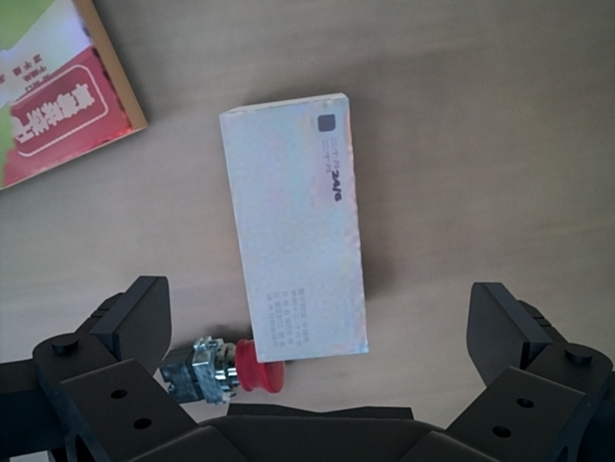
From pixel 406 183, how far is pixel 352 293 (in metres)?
0.080

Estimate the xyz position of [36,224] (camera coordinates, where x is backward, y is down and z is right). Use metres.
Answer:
(-0.311, -0.004, -0.162)

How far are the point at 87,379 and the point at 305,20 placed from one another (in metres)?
0.237

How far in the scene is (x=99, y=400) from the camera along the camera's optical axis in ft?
0.255

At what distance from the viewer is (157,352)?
0.454ft

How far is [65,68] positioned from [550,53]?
25.0 cm

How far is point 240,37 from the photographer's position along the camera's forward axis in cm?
27.9

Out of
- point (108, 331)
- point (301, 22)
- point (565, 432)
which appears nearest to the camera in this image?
point (565, 432)

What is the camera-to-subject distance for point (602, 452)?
0.099 m

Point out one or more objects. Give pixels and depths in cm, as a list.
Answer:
- red emergency stop button (187, 371): 31.2 cm
- white box (284, 246): 24.9 cm

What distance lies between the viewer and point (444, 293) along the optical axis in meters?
0.317

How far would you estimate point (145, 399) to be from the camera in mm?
78

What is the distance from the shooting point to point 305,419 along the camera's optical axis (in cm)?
8.4

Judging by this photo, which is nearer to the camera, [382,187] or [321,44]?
[321,44]

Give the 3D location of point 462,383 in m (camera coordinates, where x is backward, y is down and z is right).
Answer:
(-0.334, 0.098, 0.099)

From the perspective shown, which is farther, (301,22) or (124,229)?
(124,229)

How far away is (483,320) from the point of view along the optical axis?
135mm

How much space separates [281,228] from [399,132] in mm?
94
